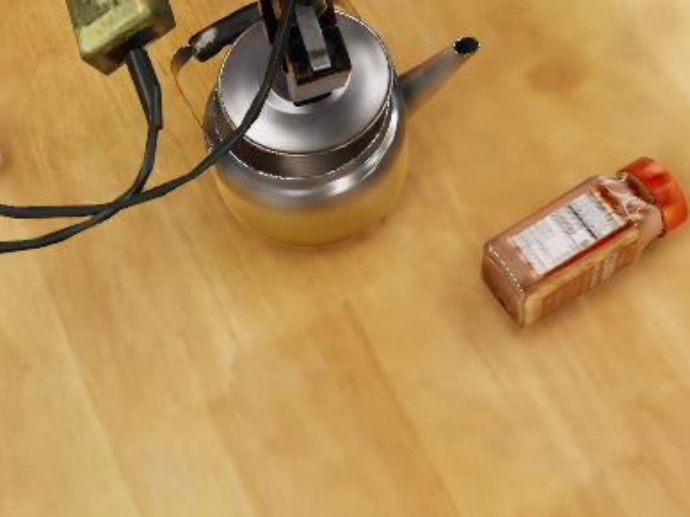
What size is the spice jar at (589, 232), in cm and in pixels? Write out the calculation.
Physical size ~ 10.0 cm
Opposite edges: (492, 294), (652, 193)
Apparent size = sqrt((652 - 492)**2 + (294 - 193)**2) = 189 px
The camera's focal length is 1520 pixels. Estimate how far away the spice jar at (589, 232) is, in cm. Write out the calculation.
Depth = focal length * physical size / apparent size = 1520 * 10.0 / 189 = 80.4 cm
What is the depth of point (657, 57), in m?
0.891
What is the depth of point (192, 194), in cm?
88.8
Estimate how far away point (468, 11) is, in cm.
92.4
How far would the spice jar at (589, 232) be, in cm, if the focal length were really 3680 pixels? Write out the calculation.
Depth = focal length * physical size / apparent size = 3680 * 10.0 / 189 = 194.7 cm
